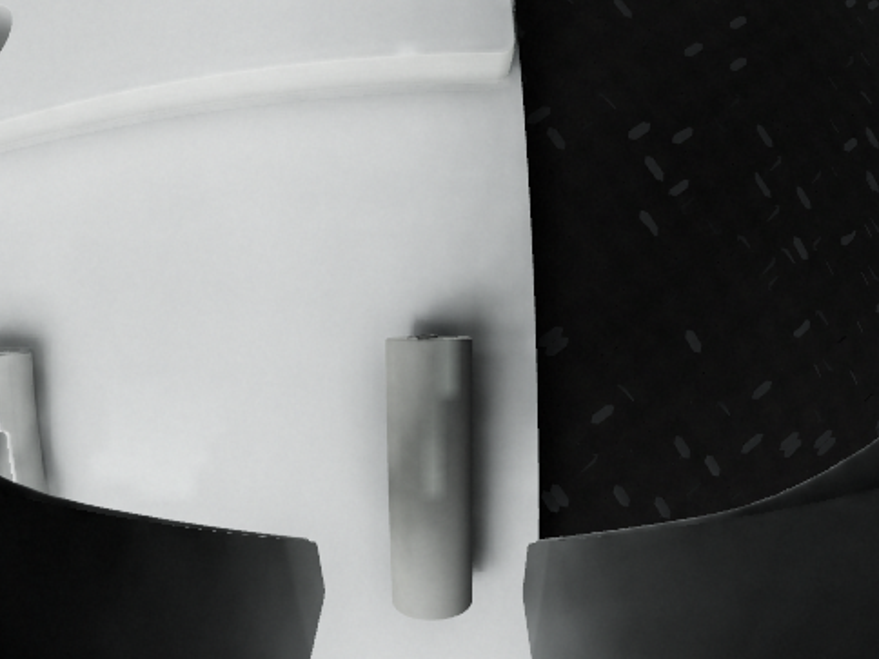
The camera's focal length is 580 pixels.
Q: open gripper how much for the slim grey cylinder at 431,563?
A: 1.4 cm
